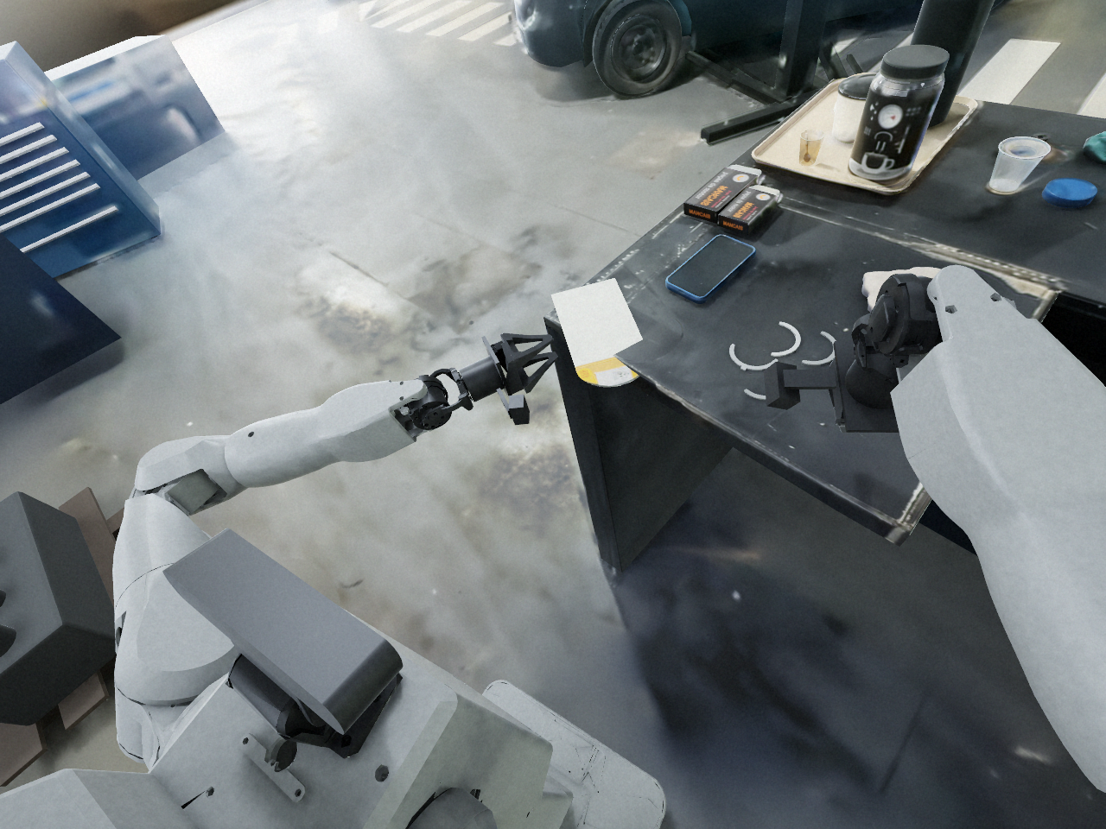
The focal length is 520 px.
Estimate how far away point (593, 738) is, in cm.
124.1
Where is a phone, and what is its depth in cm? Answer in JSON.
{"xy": [711, 273], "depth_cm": 86.8}
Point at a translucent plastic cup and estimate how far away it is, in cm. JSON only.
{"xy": [1014, 167], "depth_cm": 83.7}
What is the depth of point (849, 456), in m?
0.646
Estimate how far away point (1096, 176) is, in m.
0.860
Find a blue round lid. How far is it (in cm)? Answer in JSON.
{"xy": [1068, 195], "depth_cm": 82.3}
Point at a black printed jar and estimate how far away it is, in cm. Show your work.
Position in the image: (902, 116)
Opposite edges: (861, 116), (924, 134)
Span in the image = √((924 − 861)² + (134 − 116)²) = 66 px
Real span ≈ 10.5 cm
Depth = focal length × real span ÷ span in the image = 520 × 10.5 ÷ 66 = 82.7 cm
